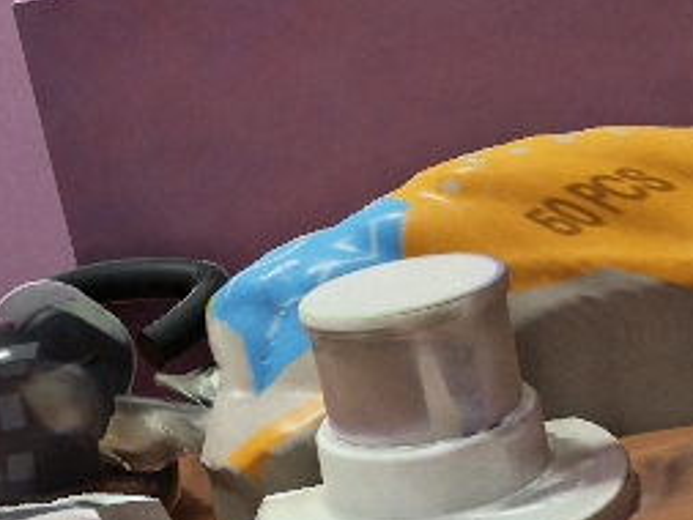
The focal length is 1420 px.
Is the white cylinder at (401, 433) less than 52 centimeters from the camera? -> yes
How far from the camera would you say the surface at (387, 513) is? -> approximately 34.8 centimeters
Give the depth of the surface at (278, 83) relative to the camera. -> approximately 47.6 centimeters
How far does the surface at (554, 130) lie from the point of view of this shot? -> approximately 50.2 centimeters
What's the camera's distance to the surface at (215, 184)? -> approximately 47.7 centimeters
